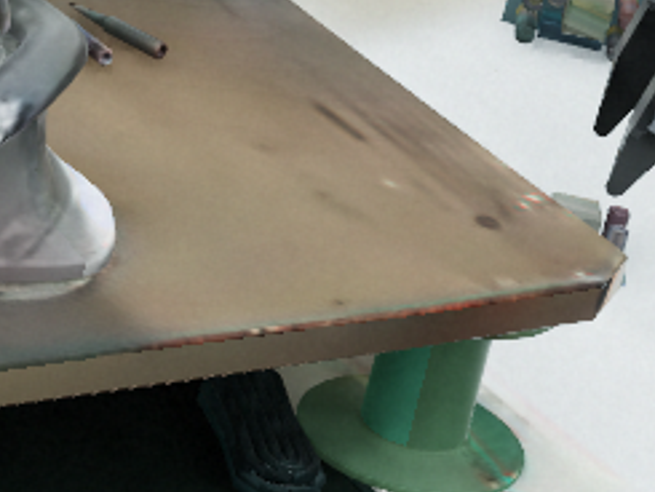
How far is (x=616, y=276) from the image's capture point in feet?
4.63

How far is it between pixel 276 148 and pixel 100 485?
151 millimetres

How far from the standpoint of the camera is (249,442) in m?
1.38

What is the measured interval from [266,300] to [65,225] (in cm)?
7.3

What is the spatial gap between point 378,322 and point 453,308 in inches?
1.30

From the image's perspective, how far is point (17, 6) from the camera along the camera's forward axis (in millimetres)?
1322

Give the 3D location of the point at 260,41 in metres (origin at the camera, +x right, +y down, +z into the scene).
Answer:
(-0.026, -0.079, 1.521)

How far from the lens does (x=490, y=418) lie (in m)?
1.46

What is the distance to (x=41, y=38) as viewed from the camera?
4.230 ft

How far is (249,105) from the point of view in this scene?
4.801ft

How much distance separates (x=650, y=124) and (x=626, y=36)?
0.248 ft

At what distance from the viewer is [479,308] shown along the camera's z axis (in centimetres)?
135.8

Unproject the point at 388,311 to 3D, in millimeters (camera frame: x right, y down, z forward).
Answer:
(21, 22, 1334)

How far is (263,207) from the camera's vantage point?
1.39m

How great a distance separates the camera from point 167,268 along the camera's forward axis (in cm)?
132.6

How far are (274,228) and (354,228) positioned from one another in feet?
0.10

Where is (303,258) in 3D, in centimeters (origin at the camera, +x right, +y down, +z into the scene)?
(-0.8, 0.4, 135.6)
